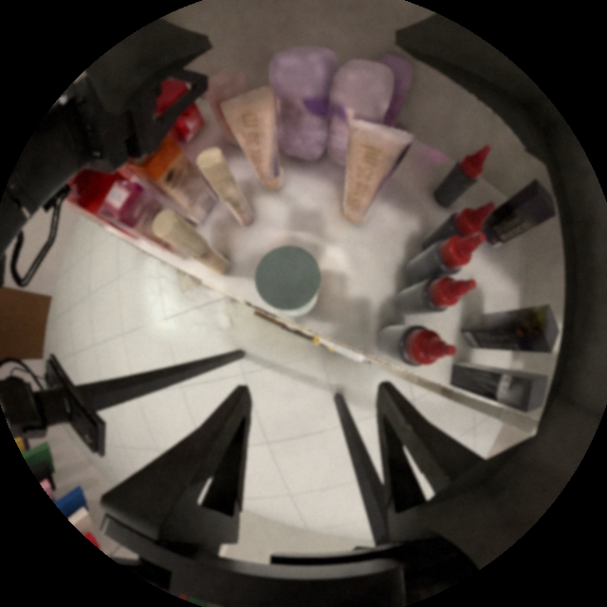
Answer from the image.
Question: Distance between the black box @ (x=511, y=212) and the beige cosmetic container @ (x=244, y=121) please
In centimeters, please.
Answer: 26.4

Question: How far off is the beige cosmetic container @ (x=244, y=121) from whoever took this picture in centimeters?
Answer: 12.4

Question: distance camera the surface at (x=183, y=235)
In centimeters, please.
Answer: 12.5

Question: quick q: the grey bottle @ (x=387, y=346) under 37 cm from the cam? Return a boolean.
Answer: true

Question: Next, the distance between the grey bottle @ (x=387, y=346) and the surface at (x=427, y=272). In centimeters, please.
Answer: 7.1

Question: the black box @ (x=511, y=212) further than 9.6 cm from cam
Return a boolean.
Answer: true

